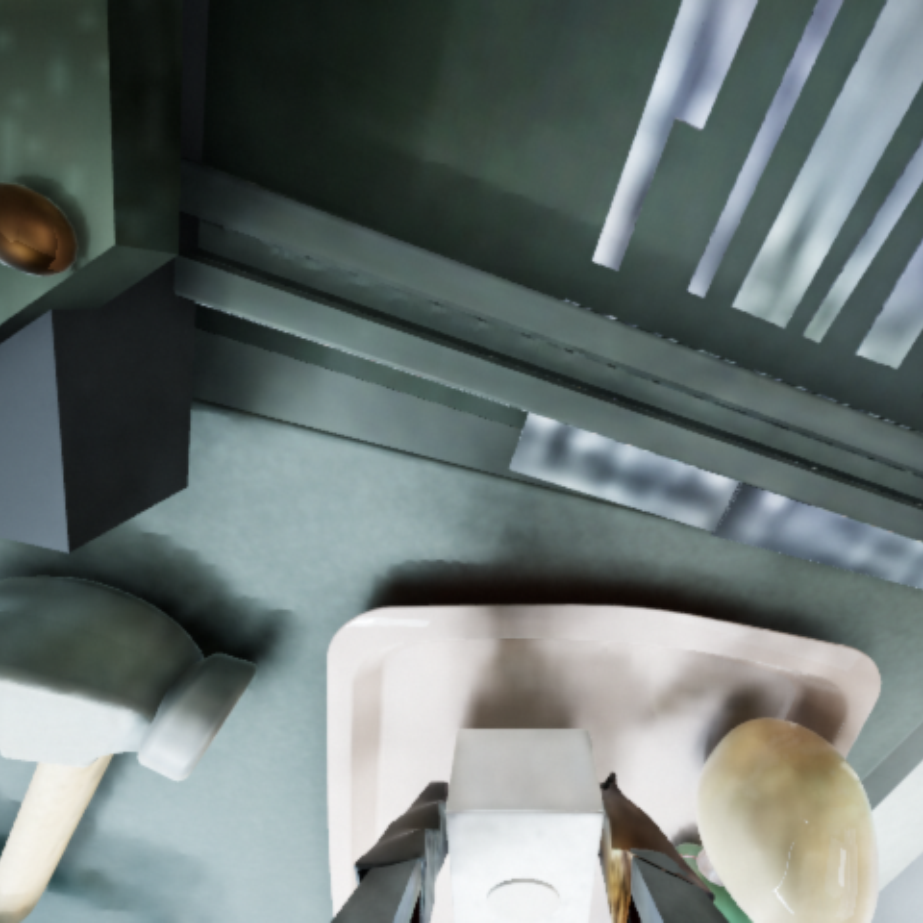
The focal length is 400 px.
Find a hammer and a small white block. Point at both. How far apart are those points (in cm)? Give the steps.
Hammer: pixel (60, 689), depth ≈ 8.4 cm
Small white block: pixel (535, 873), depth ≈ 10.0 cm
Offset across the image ≈ 11.4 cm
Depth offset = 10.0 - 8.4 = 1.6 cm
Straight-line distance = sqrt(offset across the image^2 + depth offset^2) = sqrt(11.4^2 + 1.6^2) = 11.5 cm
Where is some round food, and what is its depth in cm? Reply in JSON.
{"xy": [772, 827], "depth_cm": 9.6}
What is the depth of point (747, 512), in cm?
10.2
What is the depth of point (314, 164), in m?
0.08
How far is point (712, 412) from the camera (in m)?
0.08
